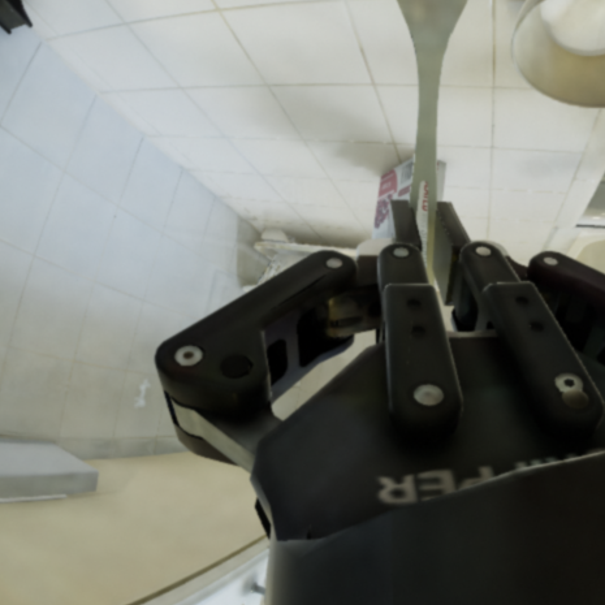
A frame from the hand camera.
distance from camera to the bowl at (583, 78), in centimetres?
~25.0 cm

Out of the surface at (342, 151) and the surface at (309, 549), which one is the farther away?
the surface at (342, 151)

Roughly how far is the surface at (309, 549) from the bowl at (583, 78) in the actual scene, in centimetres?
~32.8 cm

is the camera less than 7 cm away from the surface at (443, 16)
Answer yes or no.
no

Is the surface at (178, 150) farther from the camera than the surface at (31, 72)? Answer yes or no.
yes

Please give distance of the surface at (178, 150) from the surface at (44, 24). Use centimetres.
~29.1 cm

depth from camera for the surface at (44, 24)
Use centimetres.
~38.4 cm

